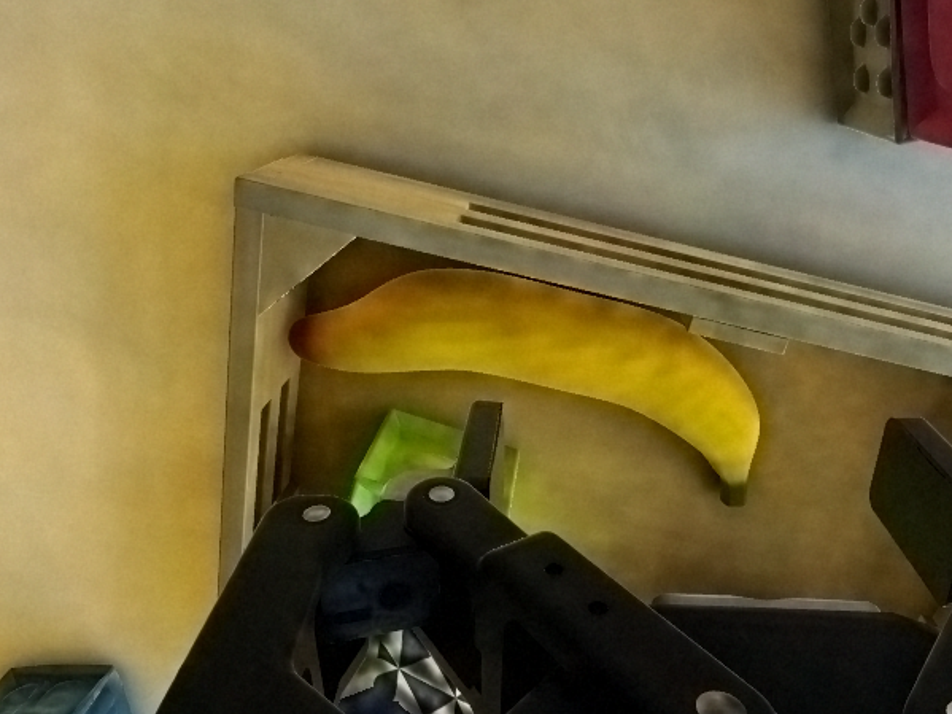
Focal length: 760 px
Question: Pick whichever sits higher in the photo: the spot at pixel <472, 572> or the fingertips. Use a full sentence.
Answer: In the photo, the fingertips appear higher than the spot at pixel <472, 572>.

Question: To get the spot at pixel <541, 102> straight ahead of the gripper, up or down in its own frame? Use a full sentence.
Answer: In the tool frame, the vertical direction toward the spot at pixel <541, 102> is up.

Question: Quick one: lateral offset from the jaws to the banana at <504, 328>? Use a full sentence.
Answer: I need to move sideways to line up with the banana at <504, 328>, and the move is 49 millimeters left.

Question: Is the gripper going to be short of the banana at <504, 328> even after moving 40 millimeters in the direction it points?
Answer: Yes

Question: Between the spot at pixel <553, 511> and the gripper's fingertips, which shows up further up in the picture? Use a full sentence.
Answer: In the picture, the gripper's fingertips appear further up.

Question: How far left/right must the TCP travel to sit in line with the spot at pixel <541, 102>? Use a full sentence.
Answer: With respect to the gripper tips, the lateral displacement of the spot at pixel <541, 102> is 39 millimeters left.

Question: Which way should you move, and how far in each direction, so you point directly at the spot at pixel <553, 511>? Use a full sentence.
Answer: To aim the arm at the spot at pixel <553, 511>, jog it 32 millimeters left and 91 millimeters down.

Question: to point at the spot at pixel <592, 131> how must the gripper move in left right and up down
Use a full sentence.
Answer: You point straight at the spot at pixel <592, 131> after moving 21 millimeters left and 56 millimeters up.

